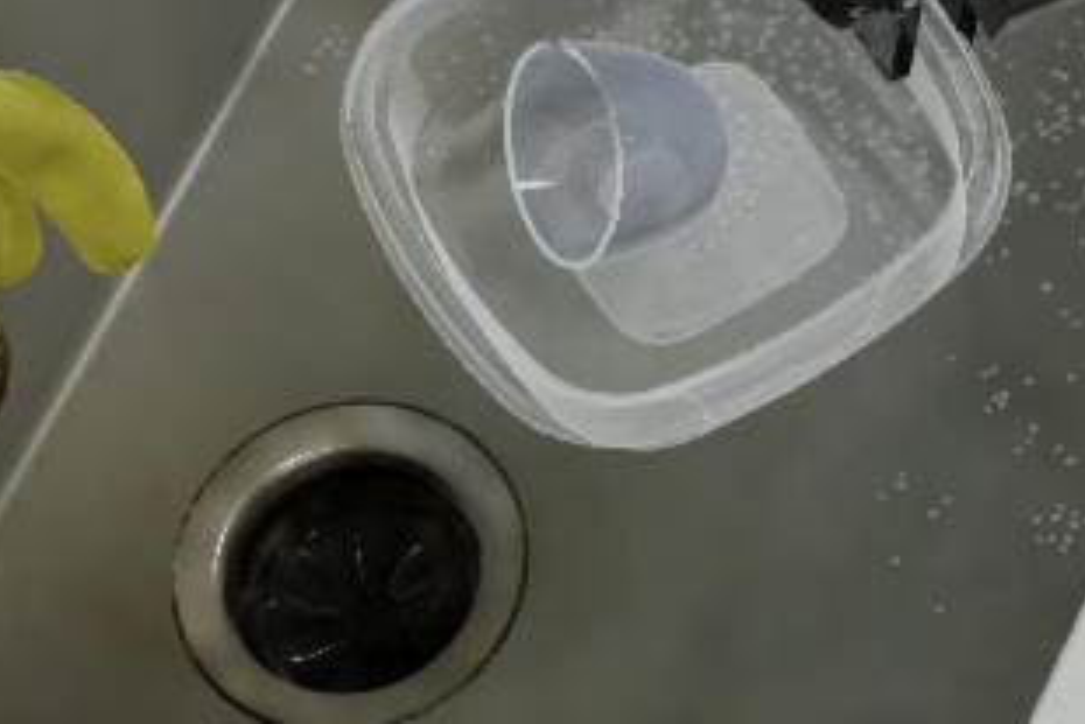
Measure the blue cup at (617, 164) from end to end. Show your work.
True size ≈ 5.9 cm
Edges: (617, 45), (617, 258)
Size in the image = 258 - 45 = 213 px
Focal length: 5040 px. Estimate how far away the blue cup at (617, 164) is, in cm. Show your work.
Distance from the camera = focal length × true size / size in the image = 5040 × 5.9 / 213 = 139.6 cm
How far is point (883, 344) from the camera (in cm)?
166.6
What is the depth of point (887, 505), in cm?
163.7
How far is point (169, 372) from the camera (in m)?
1.68
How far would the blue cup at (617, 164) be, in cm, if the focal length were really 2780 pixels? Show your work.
Distance from the camera = focal length × true size / size in the image = 2780 × 5.9 / 213 = 77.0 cm
